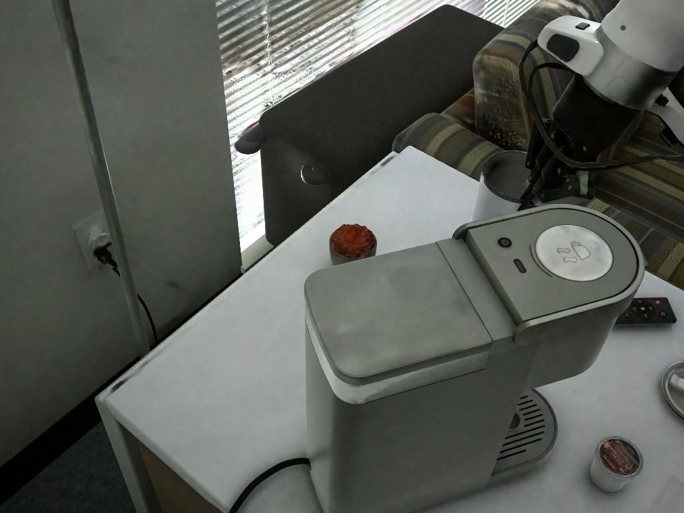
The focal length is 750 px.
1. Where along the depth axis is the small container @ (615, 462), counting from the camera?
Depth: 77.1 centimeters.
2. The gray coffeemaker @ (388, 438) vs the power cord @ (244, 496): is the first one farther from the camera?
no
3. What's the distance from my viewpoint to the spot at pixel (629, 421)?
Maybe 85.5 centimeters.
4. From the spot at pixel (602, 253), how far is the small container @ (615, 462)?
Close to 27.6 centimeters.
5. Out of the spot at pixel (605, 320) and the spot at pixel (512, 476), which is closer in?
The spot at pixel (605, 320), it seems.
6. Estimate the distance between the camera and the spot at pixel (602, 253).
61.3 centimeters.
7. i need the depth for the spot at pixel (520, 298)
Estimated at 58.0 centimeters.
